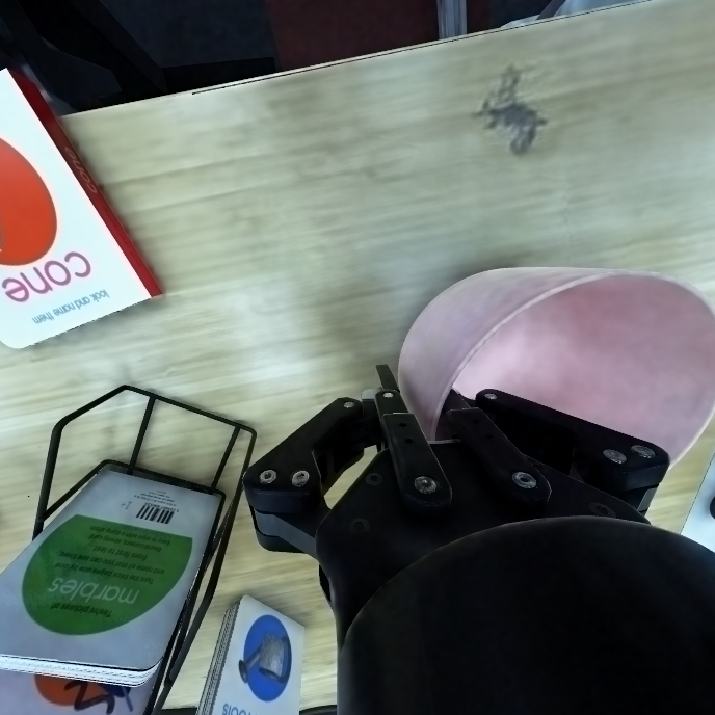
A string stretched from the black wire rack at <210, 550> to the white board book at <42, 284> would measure 181 millimeters.
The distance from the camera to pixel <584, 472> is 91 millimeters.
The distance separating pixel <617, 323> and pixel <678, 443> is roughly 62 millimeters.
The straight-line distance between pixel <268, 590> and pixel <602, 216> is 407 millimeters.
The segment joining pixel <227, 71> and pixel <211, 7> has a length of 163 millimeters.
